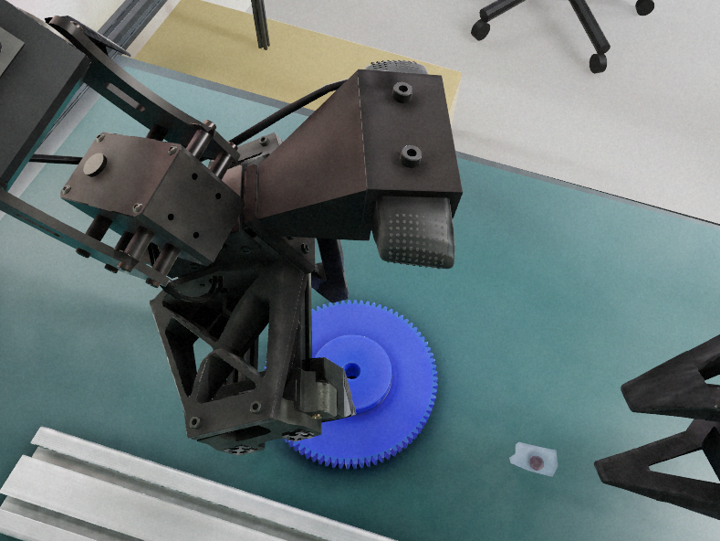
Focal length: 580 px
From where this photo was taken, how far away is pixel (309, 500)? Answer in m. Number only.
0.383
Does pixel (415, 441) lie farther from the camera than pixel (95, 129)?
No.
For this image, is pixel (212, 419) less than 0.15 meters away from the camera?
No.
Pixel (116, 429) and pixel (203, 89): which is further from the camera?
pixel (203, 89)
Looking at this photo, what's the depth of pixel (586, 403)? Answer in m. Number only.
0.417
